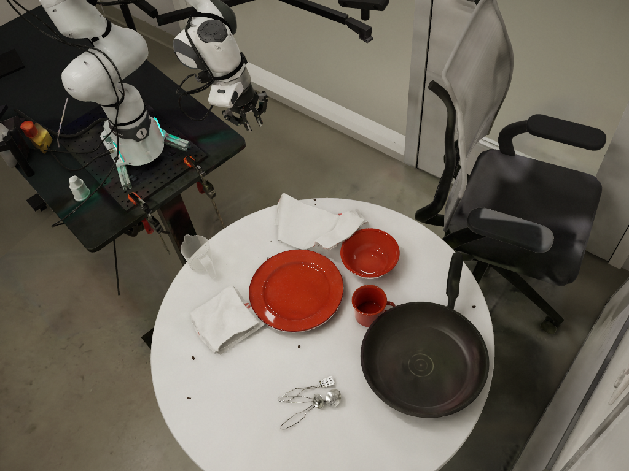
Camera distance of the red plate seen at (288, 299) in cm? 177
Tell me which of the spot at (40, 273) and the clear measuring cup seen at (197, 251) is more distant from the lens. spot at (40, 273)
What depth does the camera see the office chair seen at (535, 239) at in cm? 187
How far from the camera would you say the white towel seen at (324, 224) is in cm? 188
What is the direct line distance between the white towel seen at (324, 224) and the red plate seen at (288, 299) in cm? 26
